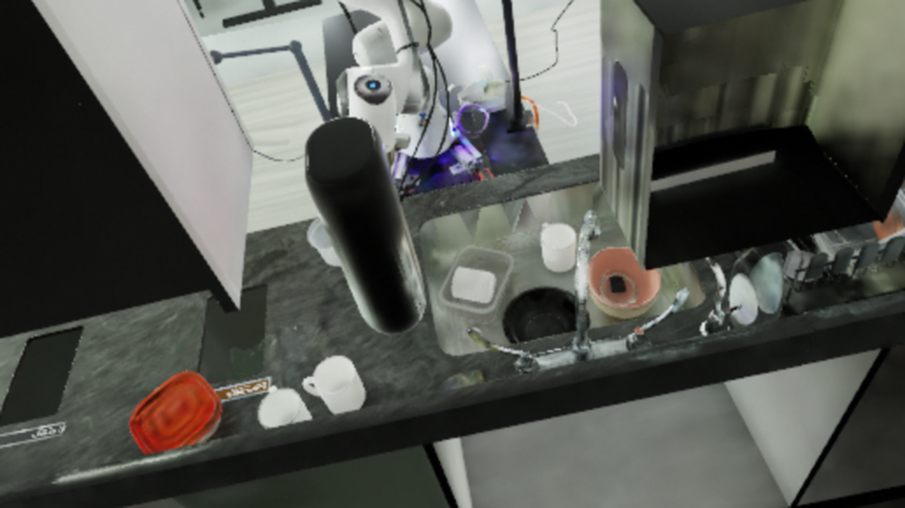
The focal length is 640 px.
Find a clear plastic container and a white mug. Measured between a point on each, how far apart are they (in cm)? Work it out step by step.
Clear plastic container: pixel (472, 258), depth ≈ 154.6 cm
White mug: pixel (558, 260), depth ≈ 146.8 cm
Offset across the image ≈ 19.0 cm
Depth offset = 154.6 − 146.8 = 7.8 cm
Straight-line distance = √(offset across the image² + depth offset²) = √(19.0² + 7.8²) = 20.5 cm
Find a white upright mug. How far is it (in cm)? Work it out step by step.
Location: (337, 368)
Edges: (324, 401), (355, 370)
Apparent size = √((355 − 324)² + (401 − 370)²) = 44 px
Physical size ≈ 8.0 cm
Distance = focal length × physical size / apparent size = 640 × 8.0 / 44 = 116.4 cm
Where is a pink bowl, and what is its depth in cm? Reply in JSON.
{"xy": [651, 286], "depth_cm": 136.7}
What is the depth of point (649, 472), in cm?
173.4
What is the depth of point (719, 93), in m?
0.950
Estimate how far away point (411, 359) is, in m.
1.249
